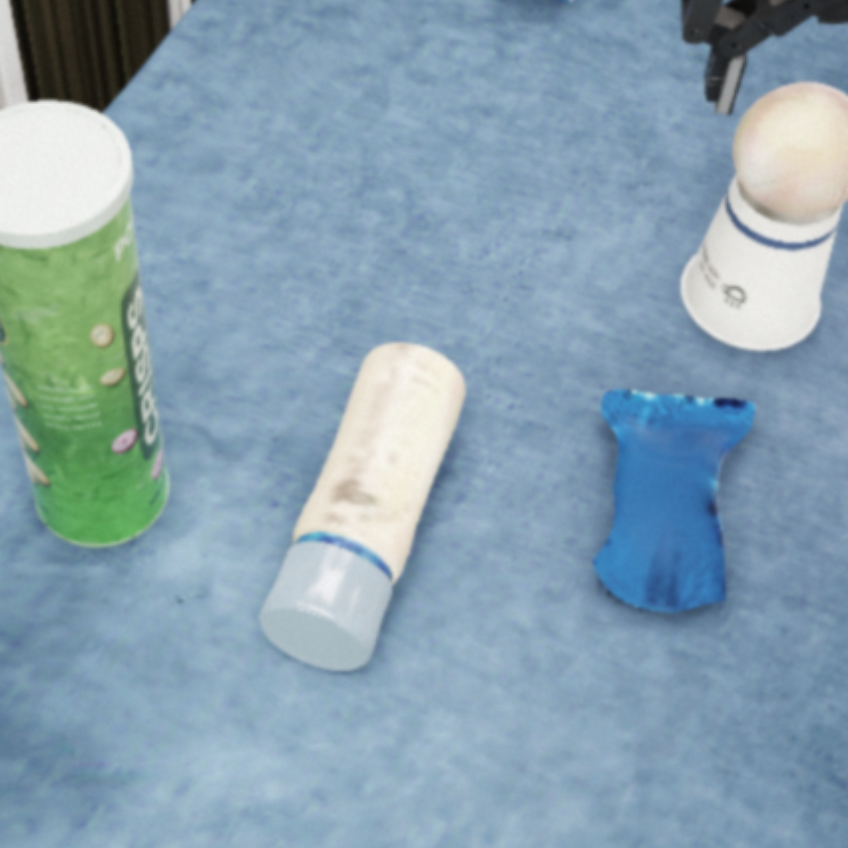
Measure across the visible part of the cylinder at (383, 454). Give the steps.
Actual size ≈ 5.0 cm
Opposite edges: (336, 436), (433, 475)
Apparent size = √((433 - 336)² + (475 - 436)²) = 105 px
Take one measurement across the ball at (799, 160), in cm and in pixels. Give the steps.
Actual size ≈ 6.3 cm
Opposite edges: (799, 84), (799, 216)
Apparent size = 216 - 84 = 132 px
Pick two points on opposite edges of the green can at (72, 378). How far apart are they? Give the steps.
Actual size ≈ 6.4 cm
Opposite edges: (6, 391), (150, 365)
Apparent size = √((150 - 6)² + (391 - 365)²) = 146 px
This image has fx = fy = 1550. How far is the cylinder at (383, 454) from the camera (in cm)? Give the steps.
Depth = focal length × actual size / apparent size = 1550 × 5.0 / 105 = 73.8 cm
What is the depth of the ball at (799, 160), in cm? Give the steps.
Depth = focal length × actual size / apparent size = 1550 × 6.3 / 132 = 74.0 cm
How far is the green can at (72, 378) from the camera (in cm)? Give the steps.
Depth = focal length × actual size / apparent size = 1550 × 6.4 / 146 = 67.9 cm
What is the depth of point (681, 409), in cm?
77.0
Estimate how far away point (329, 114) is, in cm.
93.8
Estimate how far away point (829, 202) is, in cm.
73.5
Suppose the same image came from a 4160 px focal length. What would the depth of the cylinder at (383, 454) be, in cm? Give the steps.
Depth = focal length × actual size / apparent size = 4160 × 5.0 / 105 = 198.1 cm
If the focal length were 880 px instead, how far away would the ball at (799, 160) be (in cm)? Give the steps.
Depth = focal length × actual size / apparent size = 880 × 6.3 / 132 = 42.0 cm
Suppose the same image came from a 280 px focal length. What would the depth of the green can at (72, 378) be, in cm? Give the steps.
Depth = focal length × actual size / apparent size = 280 × 6.4 / 146 = 12.3 cm
